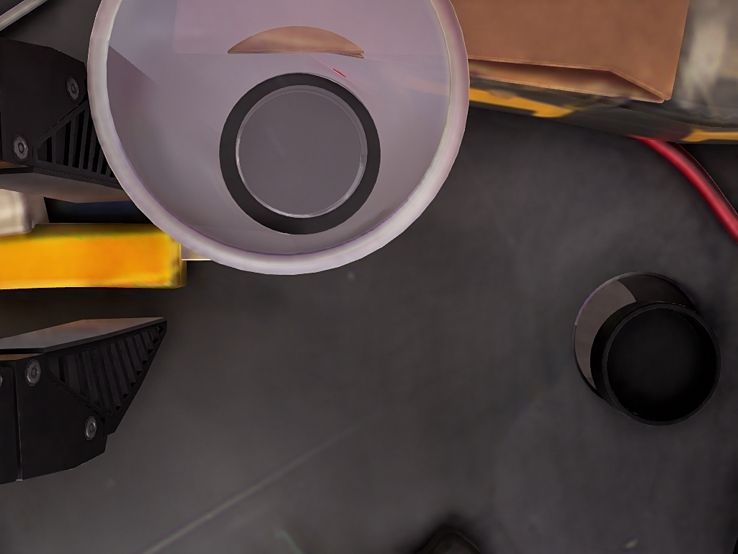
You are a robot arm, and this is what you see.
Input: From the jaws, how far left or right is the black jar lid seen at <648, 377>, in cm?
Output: 17.2 to the right
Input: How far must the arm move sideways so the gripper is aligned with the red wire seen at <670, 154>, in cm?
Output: 17.8 to the right
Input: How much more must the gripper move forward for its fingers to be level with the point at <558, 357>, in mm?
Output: 32
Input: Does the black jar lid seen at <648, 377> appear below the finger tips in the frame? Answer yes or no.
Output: Yes
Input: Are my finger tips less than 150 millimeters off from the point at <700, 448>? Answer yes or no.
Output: No
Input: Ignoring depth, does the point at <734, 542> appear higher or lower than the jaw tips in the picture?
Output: Lower
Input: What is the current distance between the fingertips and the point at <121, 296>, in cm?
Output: 1.7
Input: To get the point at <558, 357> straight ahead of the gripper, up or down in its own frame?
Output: down
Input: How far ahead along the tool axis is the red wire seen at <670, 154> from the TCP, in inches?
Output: 1.3
